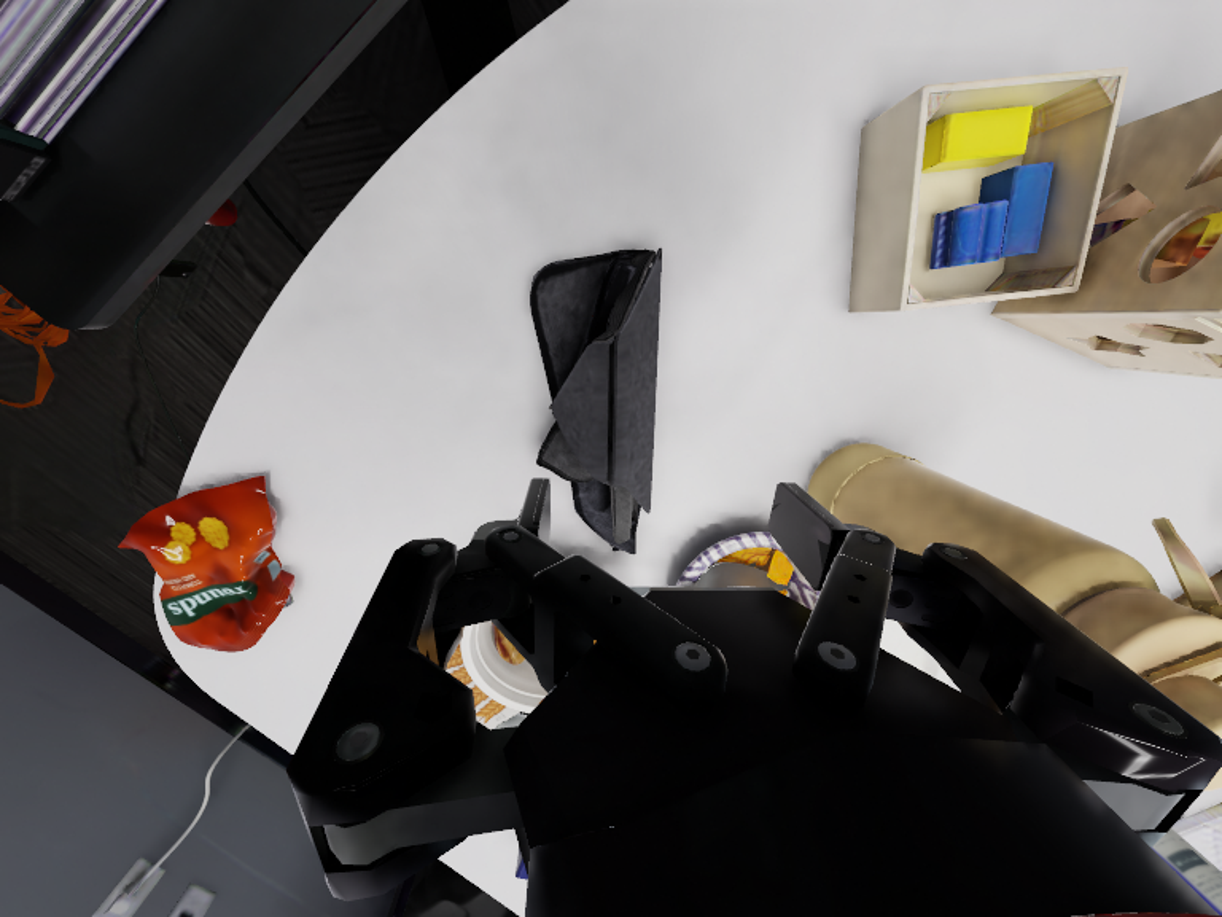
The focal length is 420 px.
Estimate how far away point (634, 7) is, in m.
0.29
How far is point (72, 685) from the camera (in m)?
1.10
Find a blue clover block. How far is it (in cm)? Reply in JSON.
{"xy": [955, 236], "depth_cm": 31.4}
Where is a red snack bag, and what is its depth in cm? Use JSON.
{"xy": [225, 554], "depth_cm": 35.6}
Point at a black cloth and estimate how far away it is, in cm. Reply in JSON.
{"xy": [613, 465], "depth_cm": 32.4}
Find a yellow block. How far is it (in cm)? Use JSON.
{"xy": [980, 145], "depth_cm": 29.7}
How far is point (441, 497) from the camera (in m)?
0.39
